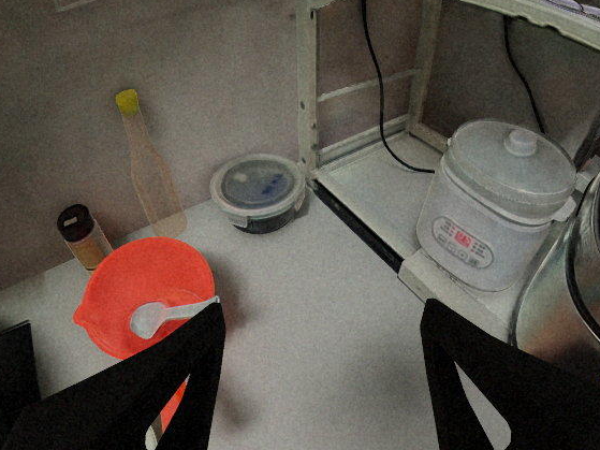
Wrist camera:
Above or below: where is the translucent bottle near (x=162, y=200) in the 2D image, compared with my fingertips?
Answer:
above
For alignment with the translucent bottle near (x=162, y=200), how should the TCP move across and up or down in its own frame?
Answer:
22.7 cm to the left, then 12.4 cm down
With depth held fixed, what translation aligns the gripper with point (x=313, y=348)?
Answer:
0.4 cm to the left, then 26.3 cm down
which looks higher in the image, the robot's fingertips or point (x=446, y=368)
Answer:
the robot's fingertips
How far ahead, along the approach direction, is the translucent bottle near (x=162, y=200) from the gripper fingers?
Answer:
34.8 cm
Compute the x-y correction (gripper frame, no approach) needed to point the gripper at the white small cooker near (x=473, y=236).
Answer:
18.2 cm to the right, then 11.8 cm down
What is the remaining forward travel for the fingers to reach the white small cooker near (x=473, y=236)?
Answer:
24.0 cm
